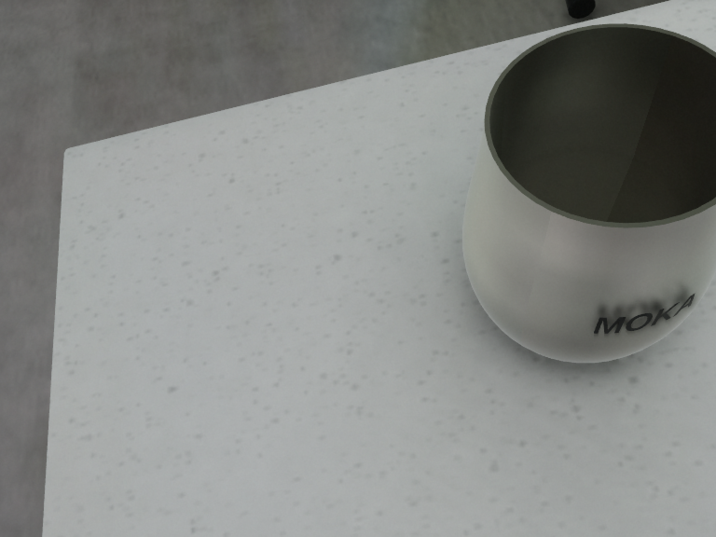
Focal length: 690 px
1. Can you tell how far point x=650, y=80 is from the camera?
Options: 13 inches | 9 inches
9 inches
2. How far from point x=603, y=185 is the metal mug at x=661, y=160? Roughly is fine.
1 inch.
3. In the actual world, point x=601, y=201 is how far from point x=269, y=341?
Options: 12 inches | 6 inches
6 inches
4. i need the depth for the metal mug at x=661, y=160
Options: 5 inches | 21 inches | 10 inches | 2 inches
10 inches
5. Measure how far point x=651, y=481 and point x=650, y=80 are from each other.
Options: 6 inches | 9 inches
6 inches
